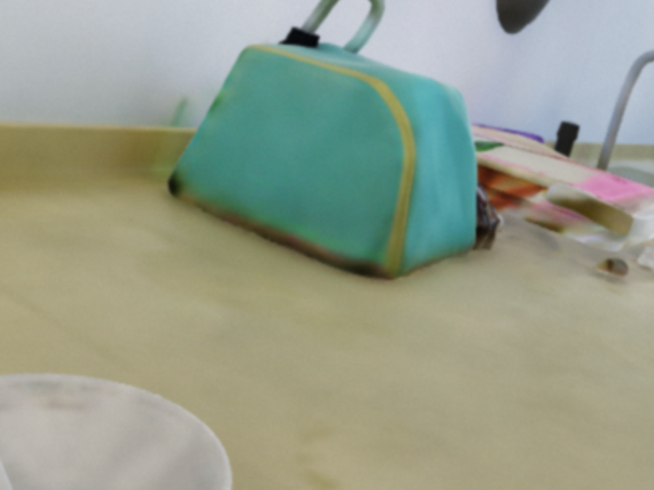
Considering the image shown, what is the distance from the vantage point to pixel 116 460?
0.890 ft

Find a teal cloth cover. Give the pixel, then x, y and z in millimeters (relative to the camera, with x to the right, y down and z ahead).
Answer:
(355, 134), at (24, -92, 662)

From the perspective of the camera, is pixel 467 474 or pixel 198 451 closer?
pixel 198 451

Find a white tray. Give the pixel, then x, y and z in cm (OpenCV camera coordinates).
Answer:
(565, 185), at (25.4, -6.4, 83.6)

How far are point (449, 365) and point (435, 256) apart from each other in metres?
0.223

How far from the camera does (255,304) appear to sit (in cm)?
54.4

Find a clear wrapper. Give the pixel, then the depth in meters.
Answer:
(651, 258), 0.977 meters

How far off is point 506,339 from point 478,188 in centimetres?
25.9

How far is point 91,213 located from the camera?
0.658m

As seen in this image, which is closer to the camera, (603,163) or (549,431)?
(549,431)

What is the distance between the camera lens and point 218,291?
55.3cm

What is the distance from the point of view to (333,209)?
0.665 metres

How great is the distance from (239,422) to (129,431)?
4.69 inches

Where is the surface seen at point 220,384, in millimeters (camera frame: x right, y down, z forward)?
(-56, 74, 424)

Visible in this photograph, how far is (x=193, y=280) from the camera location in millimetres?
562

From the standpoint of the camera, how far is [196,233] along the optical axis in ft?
2.201

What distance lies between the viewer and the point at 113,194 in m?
0.726

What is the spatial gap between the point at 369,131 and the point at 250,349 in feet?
0.832

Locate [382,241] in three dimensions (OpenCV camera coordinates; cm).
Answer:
(4.6, -0.3, 65.0)

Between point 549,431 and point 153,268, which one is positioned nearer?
point 549,431
